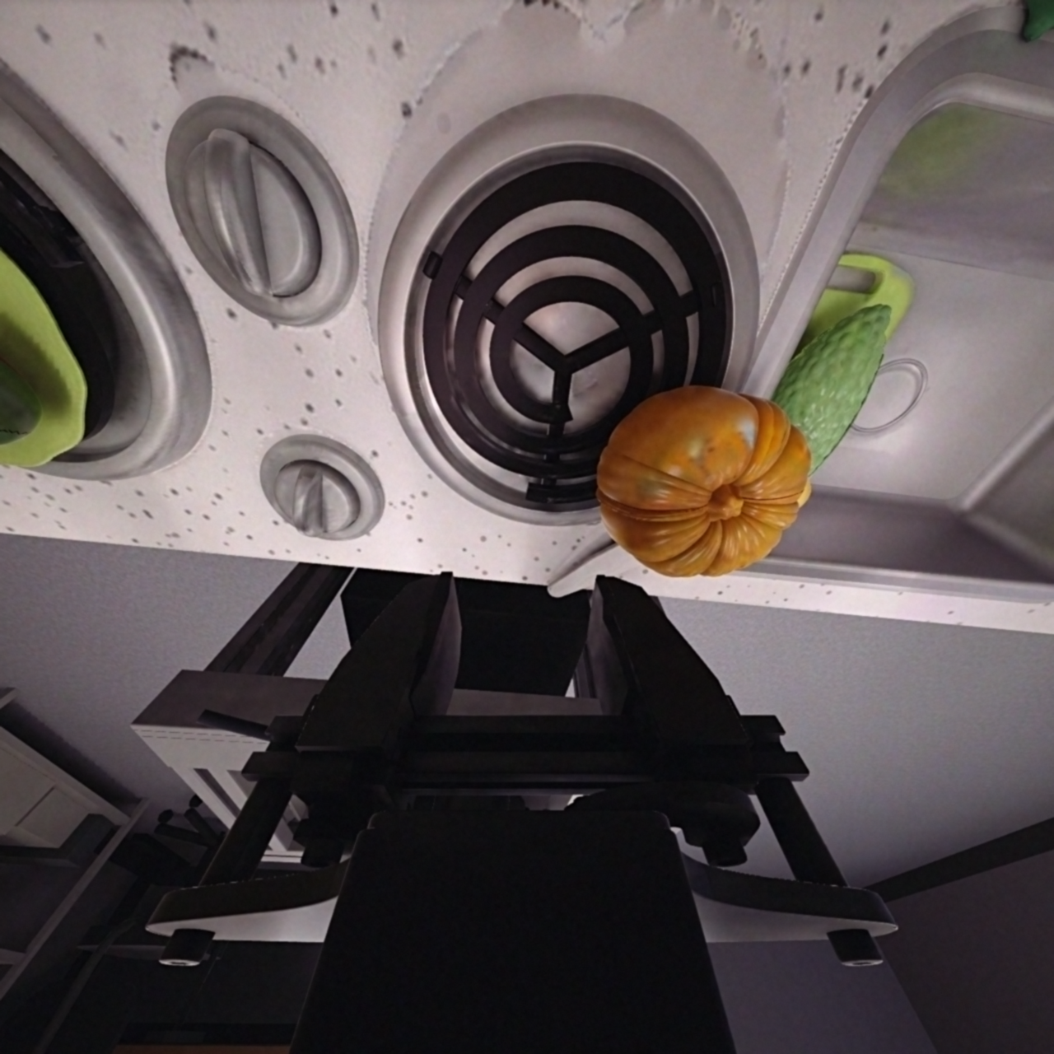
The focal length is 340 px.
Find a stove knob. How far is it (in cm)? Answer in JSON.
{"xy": [240, 178], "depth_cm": 9.2}
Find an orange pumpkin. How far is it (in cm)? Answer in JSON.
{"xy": [659, 534], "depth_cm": 9.8}
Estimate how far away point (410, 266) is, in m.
0.10
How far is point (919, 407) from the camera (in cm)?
20.2
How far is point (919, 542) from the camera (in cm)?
20.9
